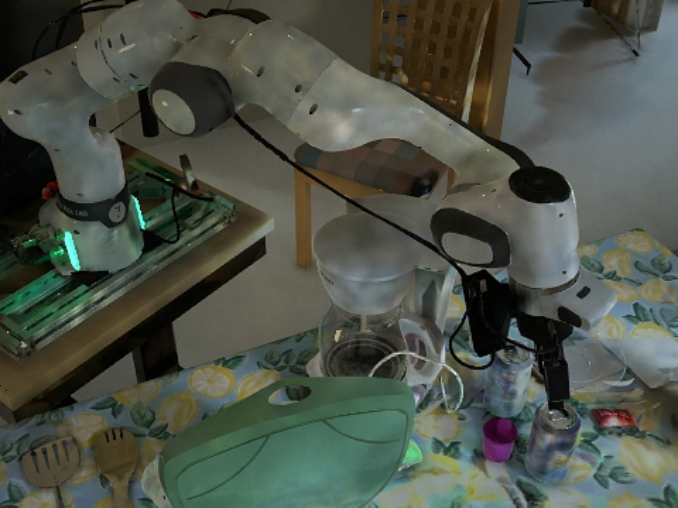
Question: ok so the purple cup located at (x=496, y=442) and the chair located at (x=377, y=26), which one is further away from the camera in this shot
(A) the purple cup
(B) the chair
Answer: B

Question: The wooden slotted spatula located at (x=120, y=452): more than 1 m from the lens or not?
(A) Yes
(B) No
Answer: A

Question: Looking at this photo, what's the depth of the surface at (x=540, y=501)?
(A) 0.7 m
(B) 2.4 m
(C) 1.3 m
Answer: C

